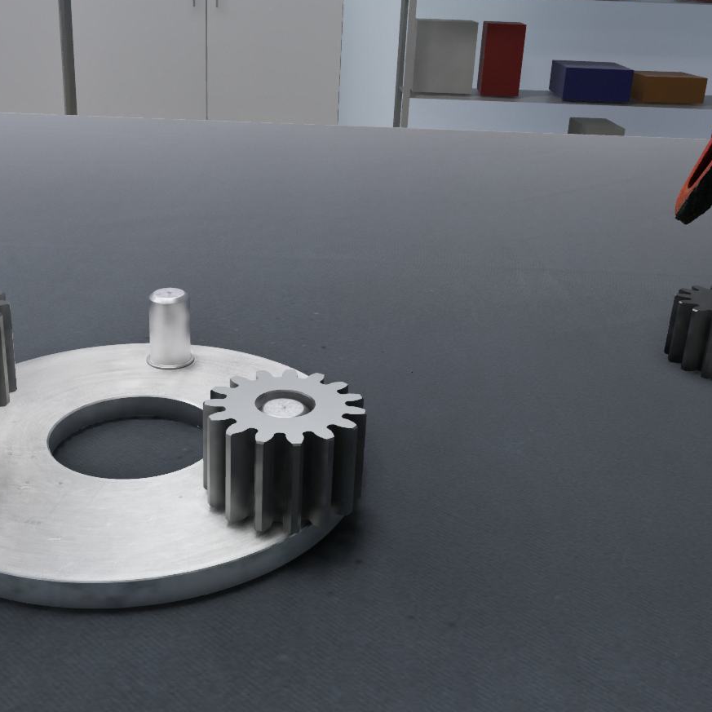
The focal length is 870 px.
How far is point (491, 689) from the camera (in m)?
0.182
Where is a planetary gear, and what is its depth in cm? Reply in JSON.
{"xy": [271, 453], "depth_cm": 21.0}
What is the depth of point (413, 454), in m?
0.271
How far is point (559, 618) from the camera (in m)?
0.203
